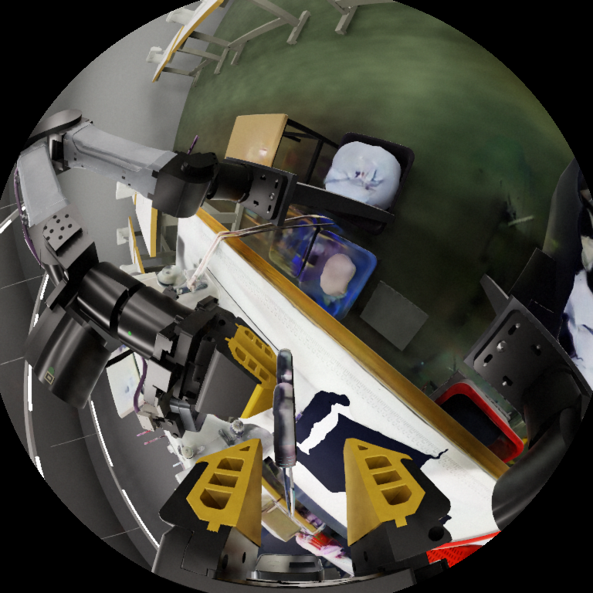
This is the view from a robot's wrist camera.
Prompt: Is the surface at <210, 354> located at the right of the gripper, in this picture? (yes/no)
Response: no

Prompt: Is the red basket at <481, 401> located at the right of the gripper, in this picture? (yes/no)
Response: yes

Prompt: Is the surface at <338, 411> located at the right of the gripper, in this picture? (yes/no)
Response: yes

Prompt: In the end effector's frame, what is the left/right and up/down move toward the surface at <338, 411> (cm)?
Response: To center the surface at <338, 411> on the tool axis, the gripper moves 6.5 centimeters to the right and 15.8 centimeters down.

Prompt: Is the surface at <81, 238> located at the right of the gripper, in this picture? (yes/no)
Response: no

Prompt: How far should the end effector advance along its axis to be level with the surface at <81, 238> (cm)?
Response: 4.4 centimeters from the fingertips.

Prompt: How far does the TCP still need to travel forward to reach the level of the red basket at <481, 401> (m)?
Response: The red basket at <481, 401>: 0.144 meters.

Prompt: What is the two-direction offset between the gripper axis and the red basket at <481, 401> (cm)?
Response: It's 37.2 centimeters to the right and 17.3 centimeters down in the gripper's frame.

